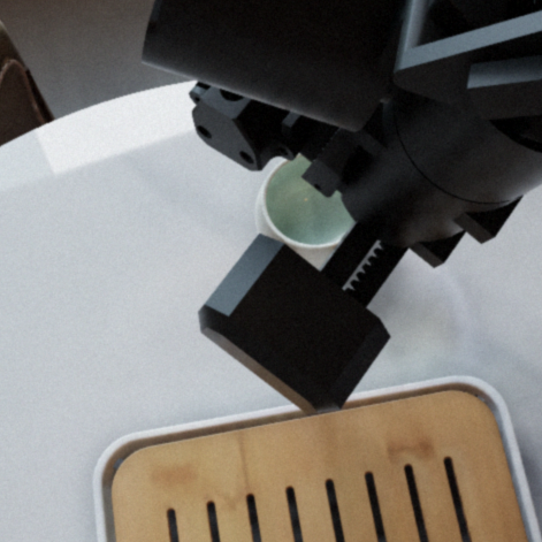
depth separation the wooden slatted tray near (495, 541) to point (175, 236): 10.1 centimeters.
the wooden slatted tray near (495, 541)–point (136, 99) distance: 32.3 centimeters.
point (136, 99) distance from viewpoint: 53.9 centimeters.
